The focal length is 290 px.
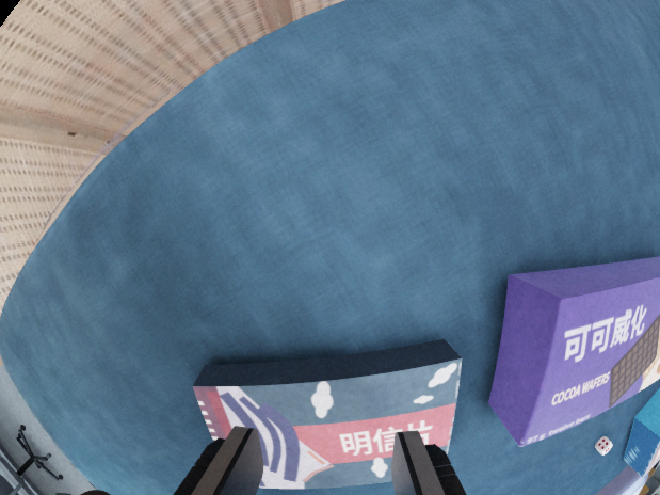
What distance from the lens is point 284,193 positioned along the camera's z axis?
0.140 m

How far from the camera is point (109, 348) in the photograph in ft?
0.510

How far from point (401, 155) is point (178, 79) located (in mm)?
640

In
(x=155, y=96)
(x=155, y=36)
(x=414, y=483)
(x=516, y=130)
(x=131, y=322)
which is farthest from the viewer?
(x=155, y=96)

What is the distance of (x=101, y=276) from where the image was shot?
148mm

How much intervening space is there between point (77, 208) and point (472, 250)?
25.1 cm

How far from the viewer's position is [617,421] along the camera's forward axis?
0.549ft

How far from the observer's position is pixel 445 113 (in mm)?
132

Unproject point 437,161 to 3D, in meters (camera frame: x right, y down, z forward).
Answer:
(0.055, -0.045, 0.136)

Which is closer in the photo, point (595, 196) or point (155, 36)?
point (595, 196)

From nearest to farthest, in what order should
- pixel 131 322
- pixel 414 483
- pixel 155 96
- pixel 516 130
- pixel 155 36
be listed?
pixel 414 483 → pixel 516 130 → pixel 131 322 → pixel 155 36 → pixel 155 96

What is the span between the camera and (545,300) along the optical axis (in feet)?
0.352

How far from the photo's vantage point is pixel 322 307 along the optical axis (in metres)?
0.148

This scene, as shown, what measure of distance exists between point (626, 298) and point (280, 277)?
0.195 m

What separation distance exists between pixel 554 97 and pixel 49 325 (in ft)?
1.366

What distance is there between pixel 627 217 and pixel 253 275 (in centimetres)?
27.3

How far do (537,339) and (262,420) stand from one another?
150 mm

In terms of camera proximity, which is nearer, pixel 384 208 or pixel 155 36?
pixel 384 208

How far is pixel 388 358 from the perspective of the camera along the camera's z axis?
14.0 centimetres

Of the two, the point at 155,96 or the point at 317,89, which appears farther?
the point at 155,96

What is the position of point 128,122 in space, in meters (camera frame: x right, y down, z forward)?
(-0.486, -0.305, 0.530)

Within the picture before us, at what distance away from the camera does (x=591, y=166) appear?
5.20 inches

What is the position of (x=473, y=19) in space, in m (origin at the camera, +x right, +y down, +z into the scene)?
(0.085, -0.141, 0.121)
